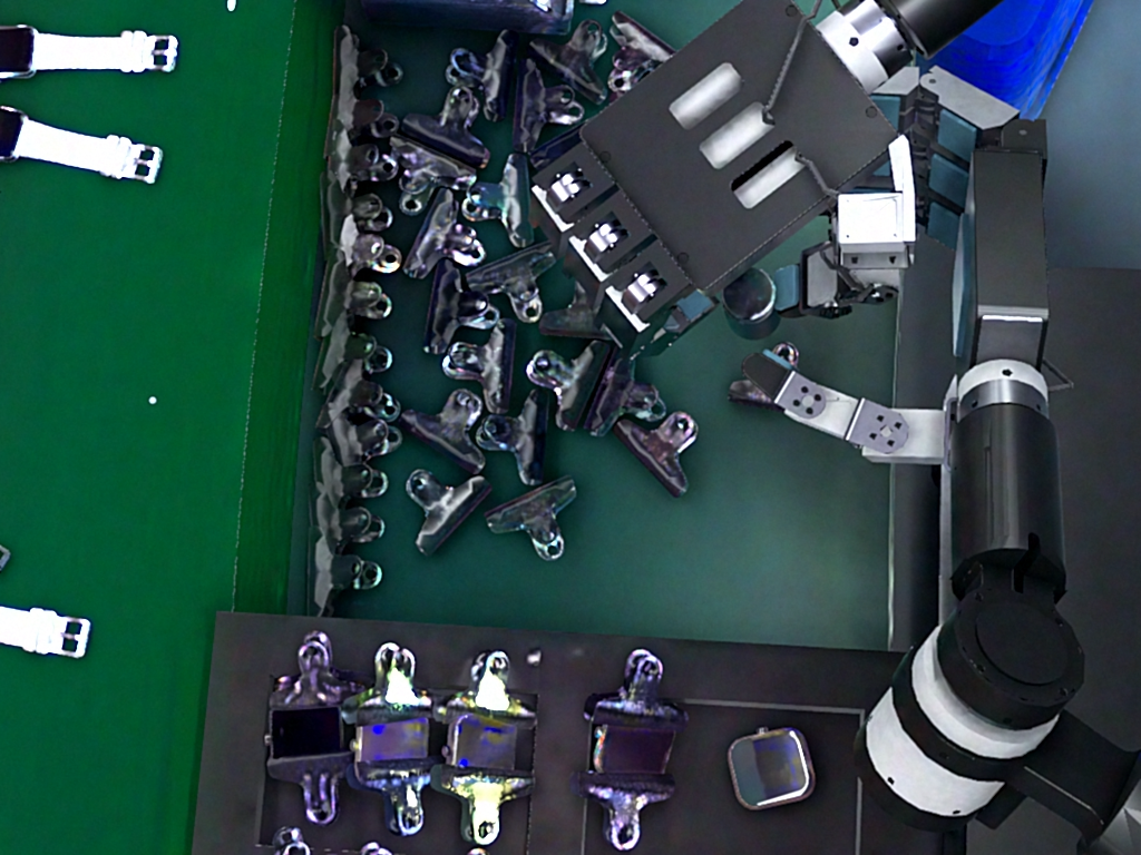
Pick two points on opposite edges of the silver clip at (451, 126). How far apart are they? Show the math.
Physical size ≈ 4.1 cm
Edge pixels: (441, 150), (469, 88)
Size in pixels = sqrt((469 - 441)^2 + (150 - 88)^2) = 68 px
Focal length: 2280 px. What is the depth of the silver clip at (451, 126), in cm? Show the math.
Distance = focal length * physical size / size in pixels = 2280 * 4.1 / 68 = 137.5 cm
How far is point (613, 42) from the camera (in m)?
1.381
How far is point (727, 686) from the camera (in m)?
1.256
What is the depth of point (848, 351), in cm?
133.0
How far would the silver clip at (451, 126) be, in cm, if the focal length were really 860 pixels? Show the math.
Distance = focal length * physical size / size in pixels = 860 * 4.1 / 68 = 51.9 cm
